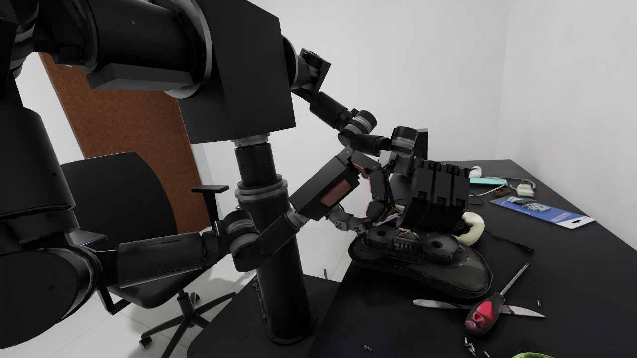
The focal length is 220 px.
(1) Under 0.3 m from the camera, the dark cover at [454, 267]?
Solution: No.
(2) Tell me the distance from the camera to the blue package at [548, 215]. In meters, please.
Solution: The photo places the blue package at [548, 215] at a depth of 0.674 m.
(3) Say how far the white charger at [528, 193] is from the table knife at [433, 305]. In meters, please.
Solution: The direct distance between the white charger at [528, 193] and the table knife at [433, 305] works out to 0.664 m.
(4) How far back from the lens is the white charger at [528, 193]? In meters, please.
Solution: From the lens, the white charger at [528, 193] is about 0.788 m away.
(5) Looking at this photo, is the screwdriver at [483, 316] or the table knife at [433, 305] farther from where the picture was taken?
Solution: Given the screwdriver at [483, 316] and the table knife at [433, 305], the farther one from the lens is the table knife.
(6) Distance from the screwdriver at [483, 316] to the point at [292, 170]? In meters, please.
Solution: The straight-line distance between the point at [292, 170] and the screwdriver at [483, 316] is 2.104 m.
